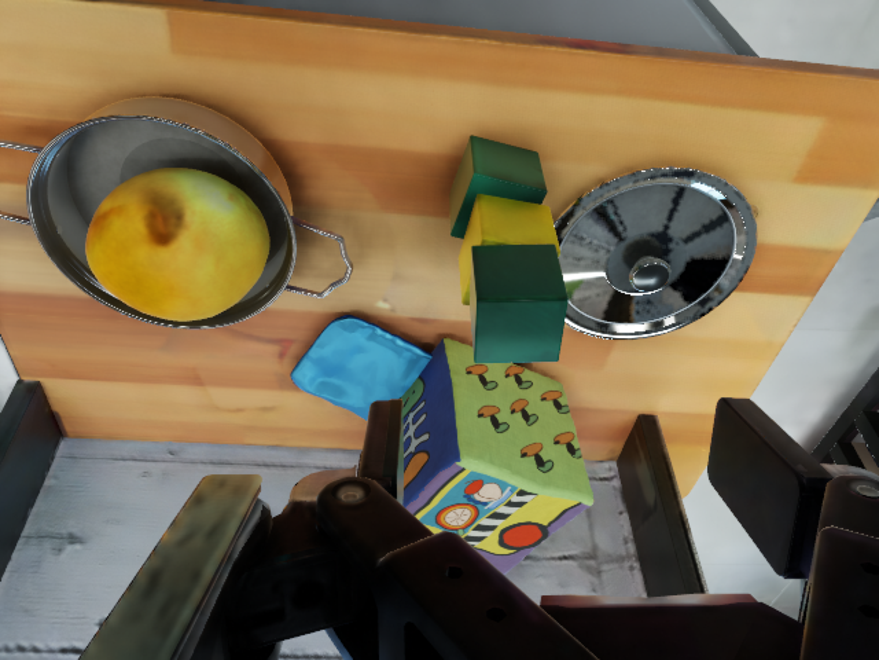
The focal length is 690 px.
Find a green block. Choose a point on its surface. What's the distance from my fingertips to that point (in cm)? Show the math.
Where the fingertips would meet: at (553, 414), depth ≈ 16.8 cm
Green block: at (503, 311), depth ≈ 21.9 cm
Ahead = object depth - fingertip depth = 21.9 - 16.8 = 5.1 cm
Right of the fingertips ≈ -0.7 cm
Down from the fingertips ≈ -2.7 cm
Total distance = √(ahead² + right² + down²) = √(5.1² + (-0.7)² + (-2.7)²) = 5.8 cm
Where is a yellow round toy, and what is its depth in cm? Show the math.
Location: (147, 250)
Opposite edges: (143, 313), (212, 174)
Apparent size = √((212 - 143)² + (313 - 174)²) = 155 px
Real size ≈ 5.7 cm
Distance = focal length · real size / apparent size = 690 · 5.7 / 155 = 25.4 cm
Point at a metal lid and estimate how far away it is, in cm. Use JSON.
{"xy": [624, 250], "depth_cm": 31.0}
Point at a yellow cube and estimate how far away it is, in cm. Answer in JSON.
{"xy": [530, 226], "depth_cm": 24.8}
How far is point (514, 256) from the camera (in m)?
0.23
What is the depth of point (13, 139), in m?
0.27
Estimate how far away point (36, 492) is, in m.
0.37
